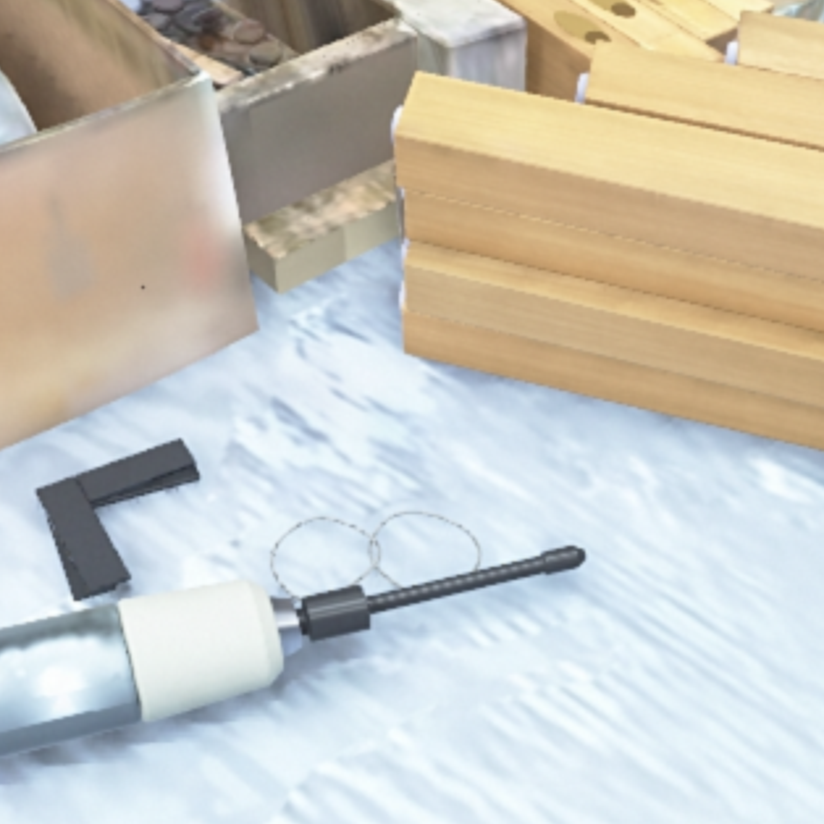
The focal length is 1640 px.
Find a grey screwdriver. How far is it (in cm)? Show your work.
Position in the image: (153, 670)
Endpoints: (166, 593), (190, 710)
Apparent span = √((190 - 166)² + (710 - 593)²) = 119 px
True span ≈ 4.1 cm
Distance from the camera = focal length · true span / apparent span = 1640 · 4.1 / 119 = 56.5 cm
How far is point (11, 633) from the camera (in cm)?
54.7
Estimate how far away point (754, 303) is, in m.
0.660
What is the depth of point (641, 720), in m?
0.590
